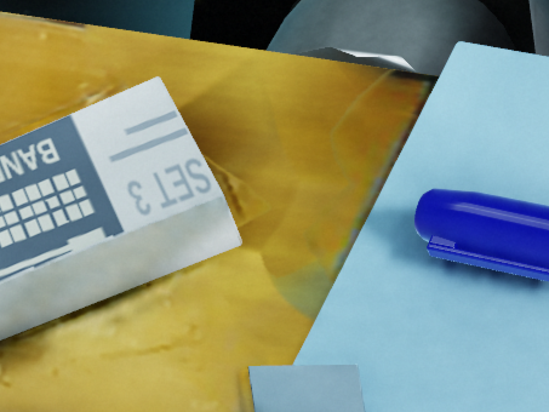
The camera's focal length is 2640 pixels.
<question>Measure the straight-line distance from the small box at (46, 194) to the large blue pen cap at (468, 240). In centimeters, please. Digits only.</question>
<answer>10.7</answer>
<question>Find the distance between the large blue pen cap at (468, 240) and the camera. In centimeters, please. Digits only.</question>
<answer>61.7</answer>
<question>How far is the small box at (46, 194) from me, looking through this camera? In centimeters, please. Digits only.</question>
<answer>64.9</answer>
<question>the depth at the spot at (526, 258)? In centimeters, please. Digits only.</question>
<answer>61.2</answer>
